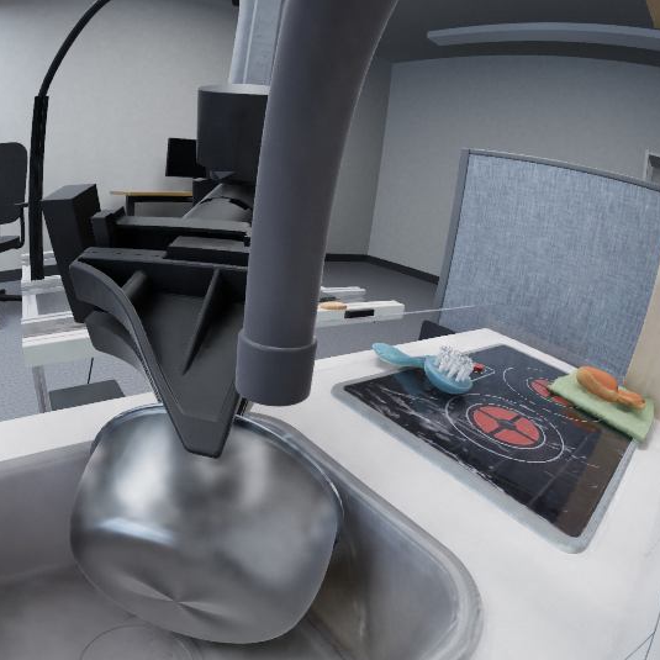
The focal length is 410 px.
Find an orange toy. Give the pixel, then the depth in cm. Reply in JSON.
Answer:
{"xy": [586, 375], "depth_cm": 33.4}

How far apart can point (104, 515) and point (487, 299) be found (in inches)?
23.82

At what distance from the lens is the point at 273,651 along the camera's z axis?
0.151m

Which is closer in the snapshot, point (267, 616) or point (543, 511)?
point (267, 616)

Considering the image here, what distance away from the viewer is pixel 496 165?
1.860 feet

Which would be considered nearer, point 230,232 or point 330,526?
point 330,526

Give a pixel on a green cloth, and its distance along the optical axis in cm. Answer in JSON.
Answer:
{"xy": [629, 420], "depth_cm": 29.2}

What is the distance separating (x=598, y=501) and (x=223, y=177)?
28.8 centimetres

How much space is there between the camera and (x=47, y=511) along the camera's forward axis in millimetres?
156

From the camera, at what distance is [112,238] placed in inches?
7.08

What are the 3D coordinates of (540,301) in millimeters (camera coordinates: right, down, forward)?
(305, -47, 544)

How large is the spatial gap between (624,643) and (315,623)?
147 mm

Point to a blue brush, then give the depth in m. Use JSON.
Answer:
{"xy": [447, 371], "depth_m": 0.300}

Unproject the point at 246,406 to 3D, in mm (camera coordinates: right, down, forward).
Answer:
(-31, 29, 150)

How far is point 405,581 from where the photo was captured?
0.150 meters

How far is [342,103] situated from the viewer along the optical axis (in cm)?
8.0

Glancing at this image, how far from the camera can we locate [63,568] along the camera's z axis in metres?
0.163

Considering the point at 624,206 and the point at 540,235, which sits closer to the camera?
the point at 624,206

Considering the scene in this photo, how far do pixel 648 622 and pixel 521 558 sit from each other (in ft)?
0.234

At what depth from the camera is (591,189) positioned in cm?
46.3

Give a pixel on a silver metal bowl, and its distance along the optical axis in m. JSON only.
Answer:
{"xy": [263, 558], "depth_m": 0.112}
